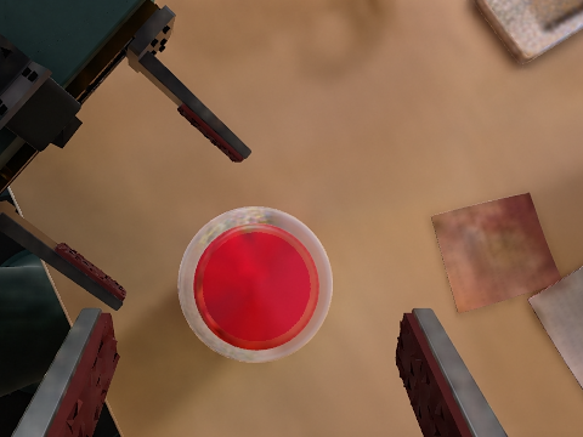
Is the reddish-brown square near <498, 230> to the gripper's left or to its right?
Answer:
Right, I think.
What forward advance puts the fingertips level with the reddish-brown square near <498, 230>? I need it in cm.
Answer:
20cm ahead.
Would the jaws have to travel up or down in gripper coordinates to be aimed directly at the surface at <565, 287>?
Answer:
It's down in the gripper's frame.
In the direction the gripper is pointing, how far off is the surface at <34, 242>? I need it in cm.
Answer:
The surface at <34, 242> is 9cm ahead.
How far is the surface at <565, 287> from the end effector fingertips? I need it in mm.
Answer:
It measures 297mm.
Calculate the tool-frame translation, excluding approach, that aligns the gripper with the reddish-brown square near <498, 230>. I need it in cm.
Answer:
Move 17cm right and 8cm down.
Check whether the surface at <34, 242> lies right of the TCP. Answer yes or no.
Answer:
no
